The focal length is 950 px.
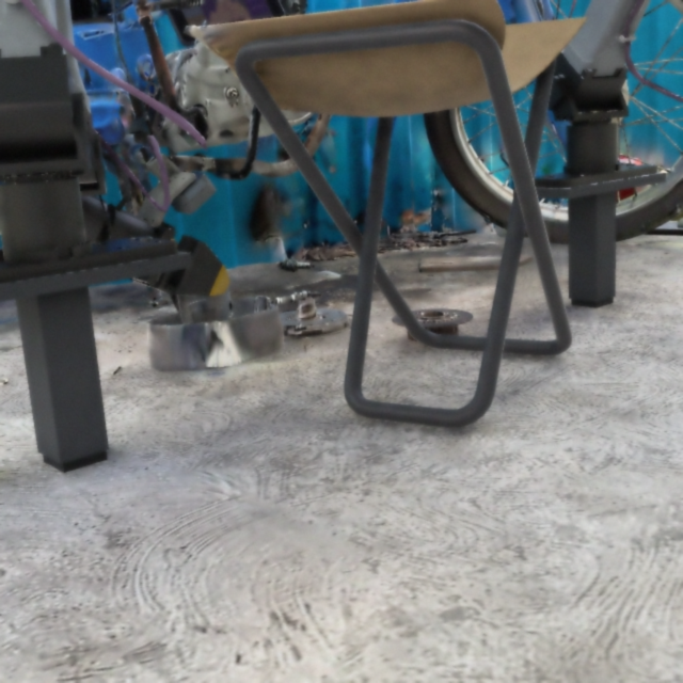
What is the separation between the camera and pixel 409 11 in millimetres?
695

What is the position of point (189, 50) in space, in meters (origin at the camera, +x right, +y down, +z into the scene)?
(-0.189, -0.362, 1.188)

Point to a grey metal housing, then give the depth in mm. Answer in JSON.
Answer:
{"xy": [226, 337], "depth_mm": 1020}

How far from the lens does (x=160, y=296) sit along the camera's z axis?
1411 millimetres

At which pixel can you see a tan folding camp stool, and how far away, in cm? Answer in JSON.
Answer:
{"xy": [415, 50], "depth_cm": 72.8}

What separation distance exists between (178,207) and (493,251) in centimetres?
77.7

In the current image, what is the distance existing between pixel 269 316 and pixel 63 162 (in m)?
0.389

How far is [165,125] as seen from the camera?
1257mm

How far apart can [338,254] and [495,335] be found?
3.104 ft

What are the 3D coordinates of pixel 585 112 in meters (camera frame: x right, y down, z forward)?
(0.302, -0.284, 1.182)

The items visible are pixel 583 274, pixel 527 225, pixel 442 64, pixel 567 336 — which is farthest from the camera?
pixel 583 274

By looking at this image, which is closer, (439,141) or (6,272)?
(6,272)

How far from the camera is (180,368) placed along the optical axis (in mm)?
1025

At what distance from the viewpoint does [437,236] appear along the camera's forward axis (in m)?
1.801

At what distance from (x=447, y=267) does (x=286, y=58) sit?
2.581 feet

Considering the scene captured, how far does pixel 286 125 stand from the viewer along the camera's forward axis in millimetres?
827

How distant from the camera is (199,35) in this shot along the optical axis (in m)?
0.779

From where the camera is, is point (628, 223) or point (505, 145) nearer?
point (505, 145)

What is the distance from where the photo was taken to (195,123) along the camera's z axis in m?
1.187
